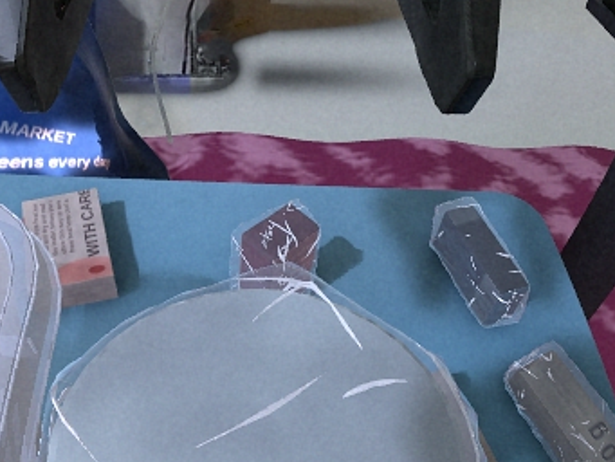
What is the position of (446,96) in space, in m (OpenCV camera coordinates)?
(0.022, -0.020, 0.086)

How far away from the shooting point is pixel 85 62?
0.550 metres

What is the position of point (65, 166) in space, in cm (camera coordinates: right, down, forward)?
(-26.9, -6.9, 60.4)

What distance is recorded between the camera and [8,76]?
0.070m

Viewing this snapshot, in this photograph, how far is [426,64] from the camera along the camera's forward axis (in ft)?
0.307

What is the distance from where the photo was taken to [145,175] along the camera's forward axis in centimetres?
66.3

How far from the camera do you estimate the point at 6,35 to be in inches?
2.69

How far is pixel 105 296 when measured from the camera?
0.303m

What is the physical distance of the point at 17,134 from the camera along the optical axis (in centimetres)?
56.9

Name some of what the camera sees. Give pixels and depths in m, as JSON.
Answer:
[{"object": "wrapped grey packet", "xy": [552, 390], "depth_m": 0.277}]

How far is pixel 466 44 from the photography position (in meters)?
0.077

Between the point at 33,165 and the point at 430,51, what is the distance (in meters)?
0.606

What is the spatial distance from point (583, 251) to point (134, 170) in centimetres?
48.6
